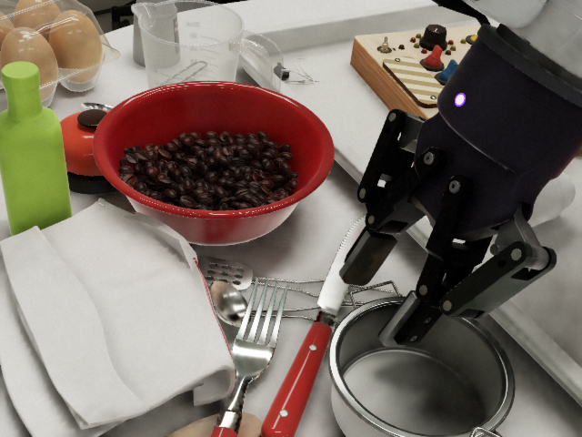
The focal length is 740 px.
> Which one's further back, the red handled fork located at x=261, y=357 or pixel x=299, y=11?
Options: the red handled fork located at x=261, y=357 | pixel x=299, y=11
pixel x=299, y=11
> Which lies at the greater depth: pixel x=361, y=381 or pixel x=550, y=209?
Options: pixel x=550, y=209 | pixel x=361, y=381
pixel x=550, y=209
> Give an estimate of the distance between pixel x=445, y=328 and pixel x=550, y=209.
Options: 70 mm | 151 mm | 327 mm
151 mm
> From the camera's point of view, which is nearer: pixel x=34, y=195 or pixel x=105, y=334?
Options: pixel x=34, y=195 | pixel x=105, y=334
pixel x=105, y=334
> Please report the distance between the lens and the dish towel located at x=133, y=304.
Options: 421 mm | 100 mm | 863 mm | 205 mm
421 mm
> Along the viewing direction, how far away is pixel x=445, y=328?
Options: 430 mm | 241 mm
430 mm
